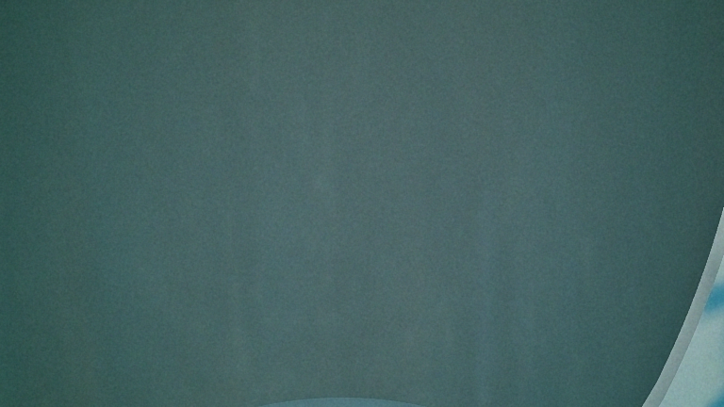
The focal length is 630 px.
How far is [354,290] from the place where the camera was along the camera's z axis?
80 mm

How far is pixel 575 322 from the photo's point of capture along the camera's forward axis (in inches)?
2.60

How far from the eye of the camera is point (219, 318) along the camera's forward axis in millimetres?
78

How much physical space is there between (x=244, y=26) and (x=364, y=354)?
0.04 meters

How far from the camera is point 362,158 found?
0.238 ft

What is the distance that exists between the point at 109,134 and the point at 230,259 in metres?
0.02

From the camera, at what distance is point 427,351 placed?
8.2cm

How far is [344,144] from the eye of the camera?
0.07 m

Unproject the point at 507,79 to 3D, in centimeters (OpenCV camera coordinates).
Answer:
(1.4, -1.2, 6.2)

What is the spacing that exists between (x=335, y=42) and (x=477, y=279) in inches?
1.24

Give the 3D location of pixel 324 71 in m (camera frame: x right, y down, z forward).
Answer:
(-0.004, -0.014, 0.068)

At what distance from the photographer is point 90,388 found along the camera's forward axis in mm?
70

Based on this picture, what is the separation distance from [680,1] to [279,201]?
4.6cm

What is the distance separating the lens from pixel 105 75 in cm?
6.0

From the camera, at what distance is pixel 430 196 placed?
0.07 meters

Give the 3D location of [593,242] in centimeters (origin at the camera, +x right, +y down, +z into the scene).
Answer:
(2.2, 0.4, 6.1)

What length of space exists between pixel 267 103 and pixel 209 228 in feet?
0.05
